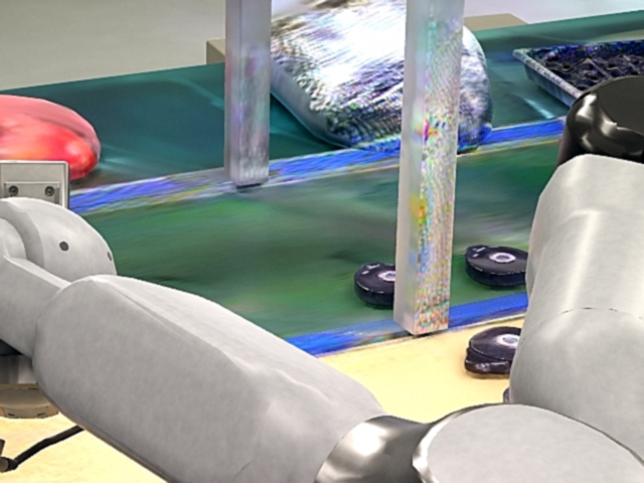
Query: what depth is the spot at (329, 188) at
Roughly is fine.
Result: Looking through the camera, the spot at (329, 188) is about 2.2 m away.
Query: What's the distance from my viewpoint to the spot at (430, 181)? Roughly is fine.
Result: The spot at (430, 181) has a depth from the camera of 1.8 m.
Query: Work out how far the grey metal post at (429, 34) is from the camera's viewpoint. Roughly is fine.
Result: The grey metal post at (429, 34) has a depth from the camera of 1.7 m.
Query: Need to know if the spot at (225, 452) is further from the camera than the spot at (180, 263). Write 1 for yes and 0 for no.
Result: 0
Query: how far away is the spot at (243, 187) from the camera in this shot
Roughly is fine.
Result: From the lens, the spot at (243, 187) is about 2.2 m away.
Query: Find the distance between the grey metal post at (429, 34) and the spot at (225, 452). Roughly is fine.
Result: Measured point to point, the grey metal post at (429, 34) and the spot at (225, 452) are 0.9 m apart.
